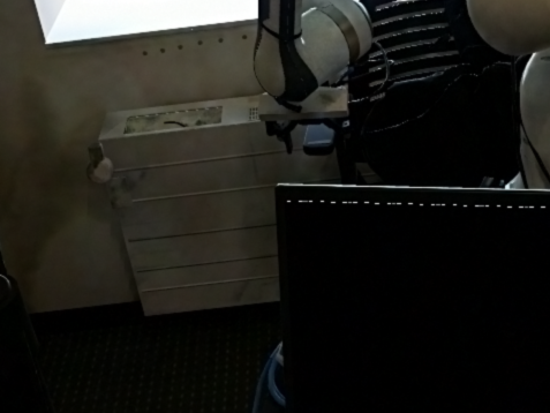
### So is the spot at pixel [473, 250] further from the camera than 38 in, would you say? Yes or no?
no

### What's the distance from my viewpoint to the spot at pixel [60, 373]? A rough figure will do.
87 in

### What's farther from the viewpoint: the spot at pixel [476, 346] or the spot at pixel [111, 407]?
the spot at pixel [111, 407]

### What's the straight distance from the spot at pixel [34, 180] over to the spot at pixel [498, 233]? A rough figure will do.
63 in

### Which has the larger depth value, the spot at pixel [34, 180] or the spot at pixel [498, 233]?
the spot at pixel [34, 180]

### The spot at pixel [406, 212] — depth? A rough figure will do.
27 in

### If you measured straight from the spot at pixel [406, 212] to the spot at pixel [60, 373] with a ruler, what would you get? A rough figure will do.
66 in

